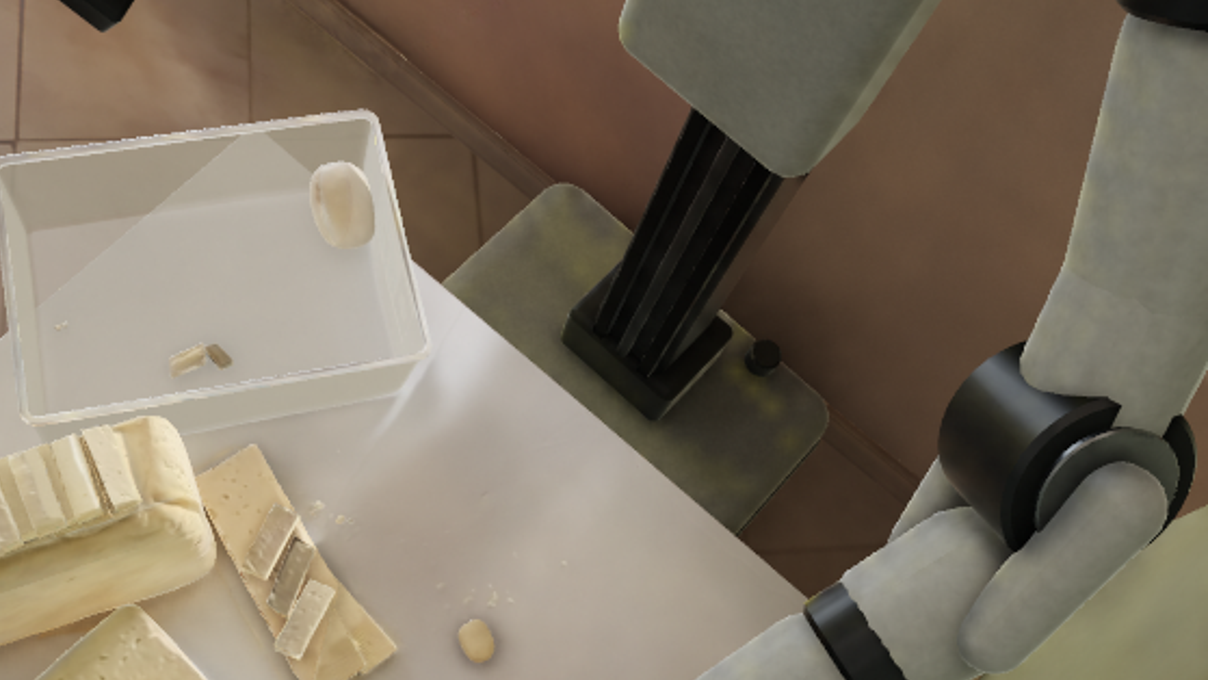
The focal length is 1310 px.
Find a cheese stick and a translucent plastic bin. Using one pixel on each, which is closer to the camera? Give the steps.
Cheese stick: at (50, 512), depth ~ 72.0 cm
Translucent plastic bin: at (351, 325), depth ~ 96.5 cm
Comparison: 72.0 < 96.5
Answer: cheese stick
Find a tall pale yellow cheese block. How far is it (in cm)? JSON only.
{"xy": [24, 587], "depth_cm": 75.1}
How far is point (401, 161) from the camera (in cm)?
189.5
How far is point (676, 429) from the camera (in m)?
1.57
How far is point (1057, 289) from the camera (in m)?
0.54
